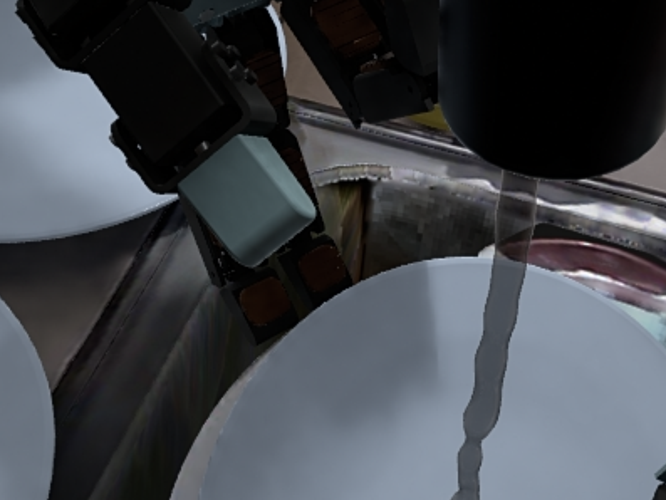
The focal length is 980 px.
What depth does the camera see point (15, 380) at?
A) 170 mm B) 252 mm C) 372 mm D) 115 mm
C)
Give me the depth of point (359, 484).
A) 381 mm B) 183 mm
A)
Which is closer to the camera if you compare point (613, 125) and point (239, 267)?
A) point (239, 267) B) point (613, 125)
B)
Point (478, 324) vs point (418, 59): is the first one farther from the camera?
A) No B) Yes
B)
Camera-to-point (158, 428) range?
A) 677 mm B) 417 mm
B)
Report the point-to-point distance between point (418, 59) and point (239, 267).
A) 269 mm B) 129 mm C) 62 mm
B)
